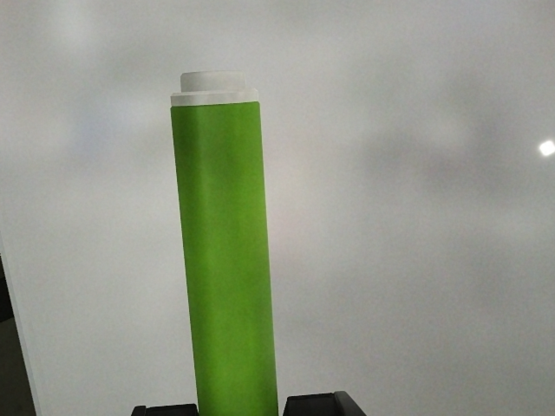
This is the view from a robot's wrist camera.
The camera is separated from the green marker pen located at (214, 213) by 91 millimetres.
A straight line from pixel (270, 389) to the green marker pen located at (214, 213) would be 35 millimetres long.
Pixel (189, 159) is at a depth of 90 millimetres.
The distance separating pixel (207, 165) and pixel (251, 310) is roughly 25 millimetres.
